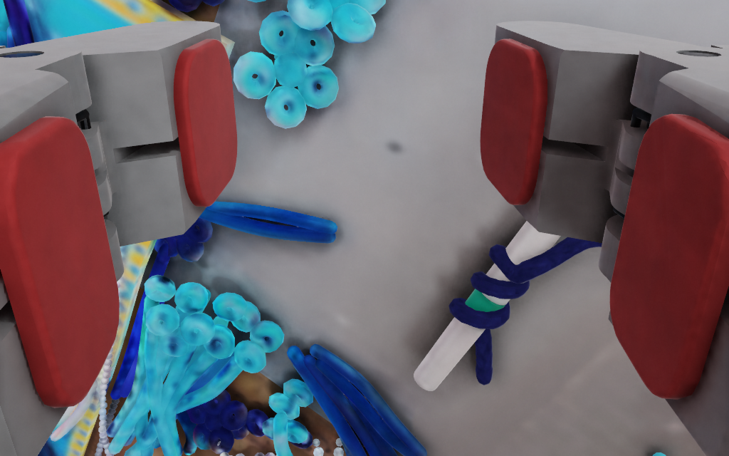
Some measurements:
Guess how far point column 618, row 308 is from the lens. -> 0.079 m
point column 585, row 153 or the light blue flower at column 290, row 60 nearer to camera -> point column 585, row 153
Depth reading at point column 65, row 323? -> 0.064 m
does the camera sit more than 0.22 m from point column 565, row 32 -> no
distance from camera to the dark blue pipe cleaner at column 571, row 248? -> 0.199 m
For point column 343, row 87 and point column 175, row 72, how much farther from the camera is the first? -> 0.117 m
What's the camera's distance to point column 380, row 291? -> 0.253 m
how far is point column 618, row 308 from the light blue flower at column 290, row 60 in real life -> 0.159 m
